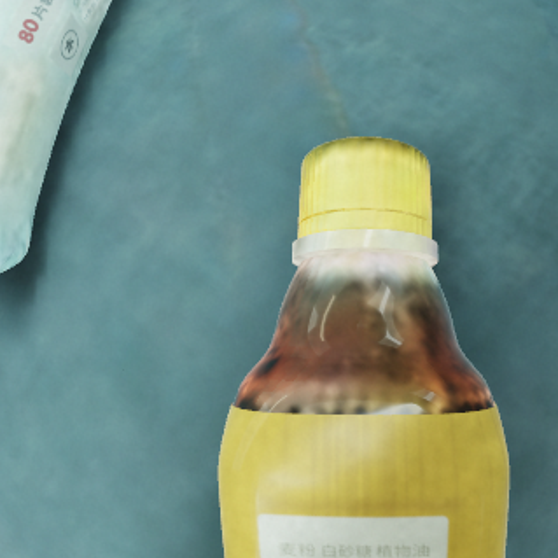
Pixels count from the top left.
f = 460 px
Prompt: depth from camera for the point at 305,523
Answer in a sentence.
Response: In camera coordinates, the point at 305,523 has a depth of 72 millimeters.

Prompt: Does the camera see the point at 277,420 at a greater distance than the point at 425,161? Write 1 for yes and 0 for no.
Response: 0

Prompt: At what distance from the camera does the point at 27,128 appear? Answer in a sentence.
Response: In this image, the depth of the point at 27,128 is roughly 139 millimeters.

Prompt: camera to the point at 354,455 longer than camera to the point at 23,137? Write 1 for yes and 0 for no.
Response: 0

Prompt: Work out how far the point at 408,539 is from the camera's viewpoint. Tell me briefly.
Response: The point at 408,539 sits 68 millimeters from the camera.

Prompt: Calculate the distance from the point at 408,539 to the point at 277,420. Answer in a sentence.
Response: A string stretched from the point at 408,539 to the point at 277,420 would measure 31 millimeters.

